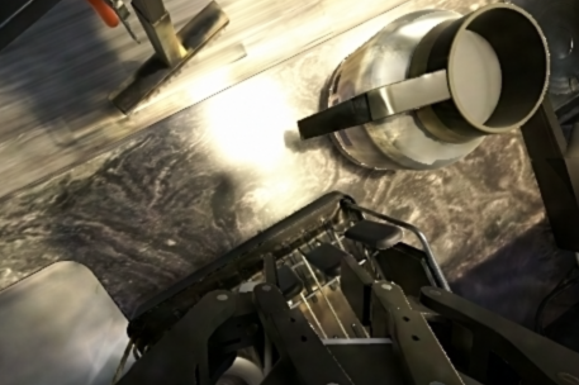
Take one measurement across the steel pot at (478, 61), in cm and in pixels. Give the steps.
True span ≈ 15.2 cm
Edges: (387, 24), (462, 158)
Span in the image = √((462 − 387)² + (158 − 24)²) = 154 px
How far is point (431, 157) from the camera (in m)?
0.260
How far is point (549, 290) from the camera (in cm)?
46.9
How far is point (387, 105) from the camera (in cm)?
19.2
